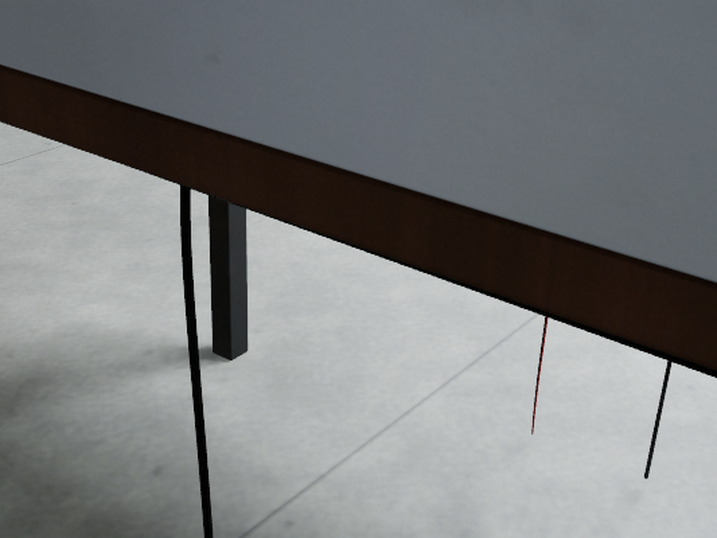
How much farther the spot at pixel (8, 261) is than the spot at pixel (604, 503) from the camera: 0.55 m.
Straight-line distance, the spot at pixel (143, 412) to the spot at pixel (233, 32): 1.23 m.
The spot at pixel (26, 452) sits 1.43 m from the camera.
